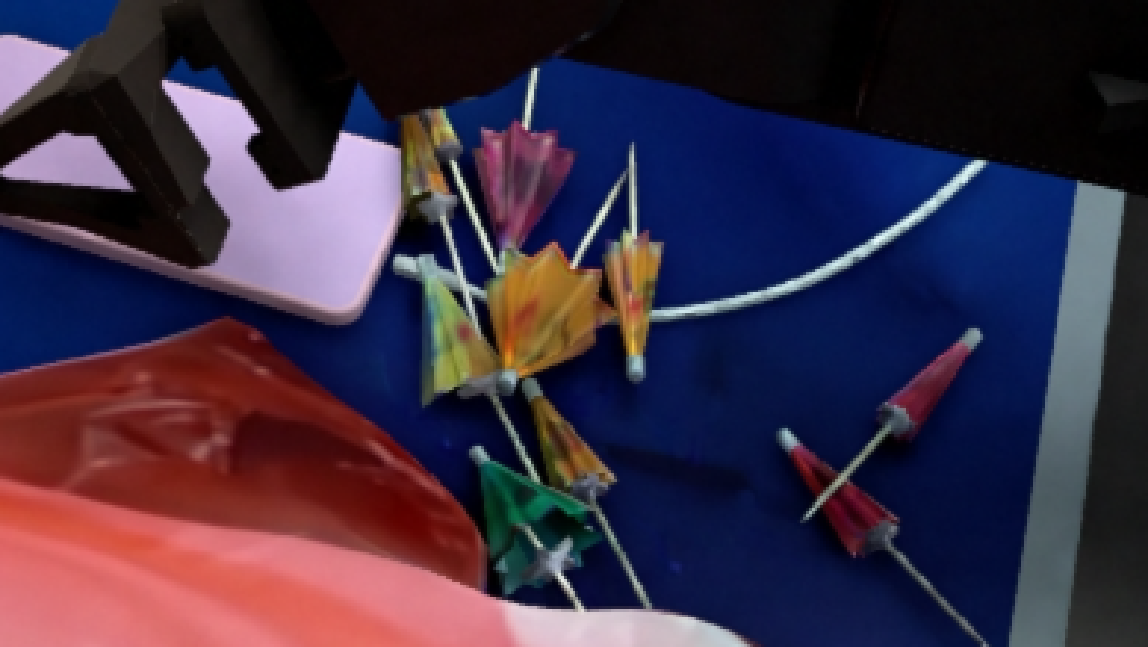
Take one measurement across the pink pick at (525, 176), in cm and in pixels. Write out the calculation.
Physical size ≈ 2.9 cm
Edges: (482, 147), (554, 195)
Apparent size = √((554 − 482)² + (195 − 147)²) = 87 px
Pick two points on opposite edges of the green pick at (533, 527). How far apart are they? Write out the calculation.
Physical size ≈ 3.2 cm
Edges: (487, 536), (592, 516)
Apparent size = √((592 − 487)² + (536 − 516)²) = 107 px
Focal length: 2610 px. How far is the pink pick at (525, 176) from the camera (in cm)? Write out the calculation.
Depth = focal length × physical size / apparent size = 2610 × 2.9 / 87 = 87.0 cm
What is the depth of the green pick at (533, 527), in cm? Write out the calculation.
Depth = focal length × physical size / apparent size = 2610 × 3.2 / 107 = 78.1 cm
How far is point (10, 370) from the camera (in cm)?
82.9
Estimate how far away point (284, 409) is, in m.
0.798
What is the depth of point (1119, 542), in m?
1.402
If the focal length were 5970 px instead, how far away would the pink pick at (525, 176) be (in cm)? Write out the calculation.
Depth = focal length × physical size / apparent size = 5970 × 2.9 / 87 = 199.0 cm
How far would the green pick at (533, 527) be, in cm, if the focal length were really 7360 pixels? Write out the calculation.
Depth = focal length × physical size / apparent size = 7360 × 3.2 / 107 = 220.1 cm
